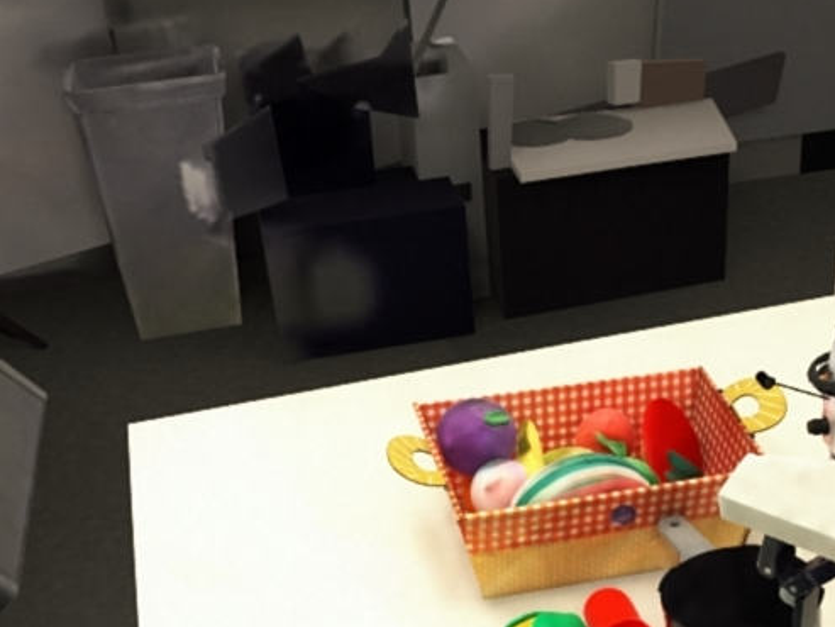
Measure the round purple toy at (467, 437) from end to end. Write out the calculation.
Physical size ≈ 6.7 cm
Endpoints: (440, 451), (511, 417)
Size in the image = √((511 - 440)² + (451 - 417)²) = 79 px
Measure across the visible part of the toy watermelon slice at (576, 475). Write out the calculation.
Physical size ≈ 9.4 cm
Endpoints: (521, 485), (636, 466)
Size in the image = √((636 - 521)² + (485 - 466)²) = 117 px
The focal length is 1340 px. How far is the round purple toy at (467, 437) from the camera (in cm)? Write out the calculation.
Depth = focal length · physical size / size in the image = 1340 · 6.7 / 79 = 113.6 cm
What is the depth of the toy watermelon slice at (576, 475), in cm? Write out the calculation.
Depth = focal length · physical size / size in the image = 1340 · 9.4 / 117 = 107.7 cm
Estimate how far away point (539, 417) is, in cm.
119.7
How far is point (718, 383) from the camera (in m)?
1.38
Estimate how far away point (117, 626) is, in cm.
232.9
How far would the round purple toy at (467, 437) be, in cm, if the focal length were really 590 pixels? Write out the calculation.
Depth = focal length · physical size / size in the image = 590 · 6.7 / 79 = 50.0 cm
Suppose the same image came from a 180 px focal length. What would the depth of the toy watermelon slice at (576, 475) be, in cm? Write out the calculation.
Depth = focal length · physical size / size in the image = 180 · 9.4 / 117 = 14.5 cm
